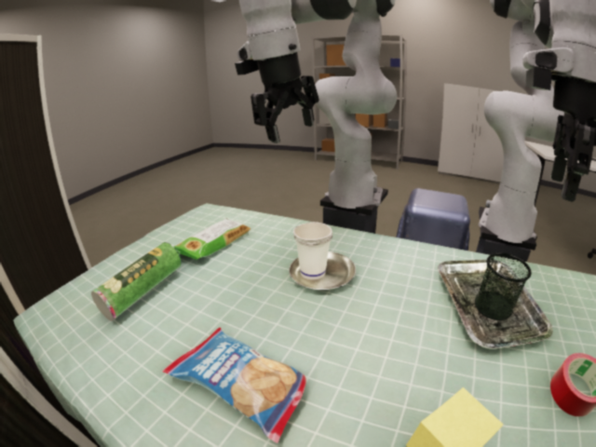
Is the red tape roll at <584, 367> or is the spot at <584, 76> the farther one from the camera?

the red tape roll at <584, 367>

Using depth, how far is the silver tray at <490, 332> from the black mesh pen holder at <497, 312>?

4.3 cm

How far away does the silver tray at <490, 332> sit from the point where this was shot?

42.2 cm

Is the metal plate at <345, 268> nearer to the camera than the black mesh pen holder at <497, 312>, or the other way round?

the black mesh pen holder

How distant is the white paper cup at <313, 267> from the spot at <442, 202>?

53.7 cm

